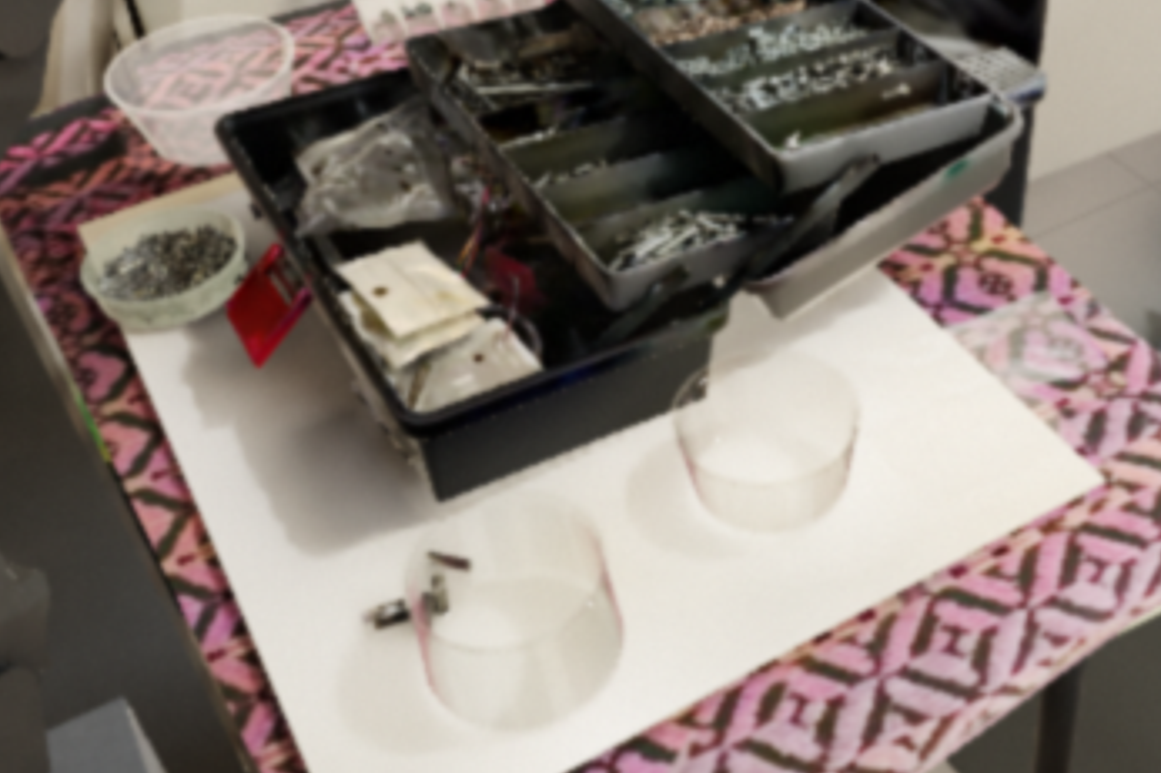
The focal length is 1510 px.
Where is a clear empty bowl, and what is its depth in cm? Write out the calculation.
Position in the image: (480, 580)
Opposite edges: (482, 495), (551, 725)
Size in the image = √((551 - 482)² + (725 - 495)²) = 240 px
Actual size ≈ 10.8 cm
Distance = focal length × actual size / size in the image = 1510 × 10.8 / 240 = 68.0 cm
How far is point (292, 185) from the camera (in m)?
0.934
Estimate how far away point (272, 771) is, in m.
0.667
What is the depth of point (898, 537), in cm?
74.1
